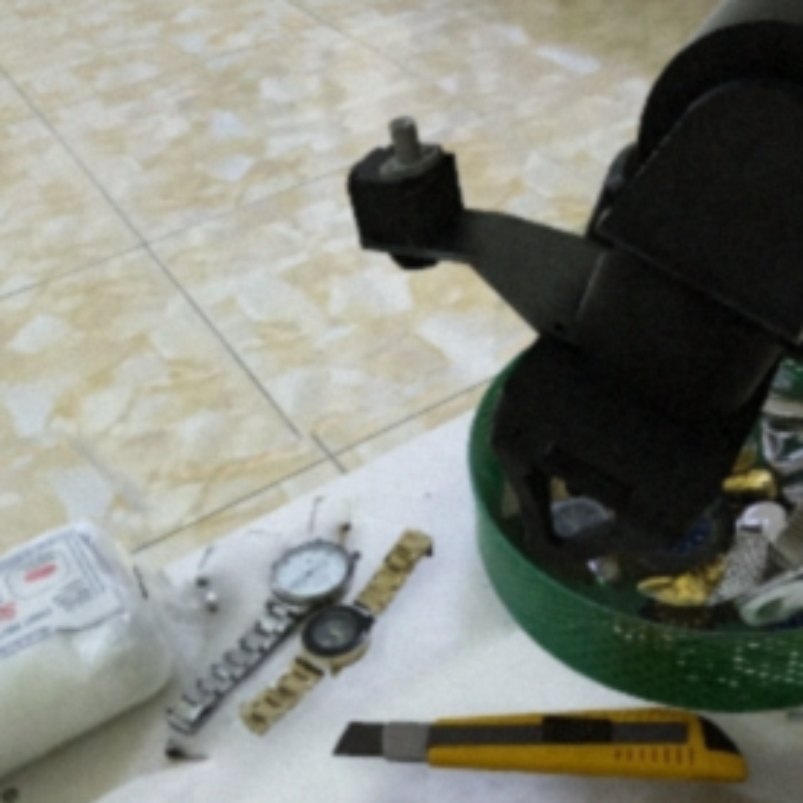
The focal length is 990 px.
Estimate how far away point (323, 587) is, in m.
0.45
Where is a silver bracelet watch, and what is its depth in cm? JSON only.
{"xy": [311, 563], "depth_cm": 46.3}
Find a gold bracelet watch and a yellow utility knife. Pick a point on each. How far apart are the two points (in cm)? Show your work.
Gold bracelet watch: pixel (334, 647), depth ≈ 44.0 cm
Yellow utility knife: pixel (676, 737), depth ≈ 38.7 cm
Offset in the image plane ≈ 14.5 cm
Depth offset = 44.0 − 38.7 = 5.3 cm
Total distance = √(offset in the image plane² + depth offset²) = √(14.5² + 5.3²) = 15.4 cm
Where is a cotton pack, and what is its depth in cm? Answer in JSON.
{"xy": [13, 656], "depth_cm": 41.0}
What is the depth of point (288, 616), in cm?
45.2
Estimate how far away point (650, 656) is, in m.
0.39
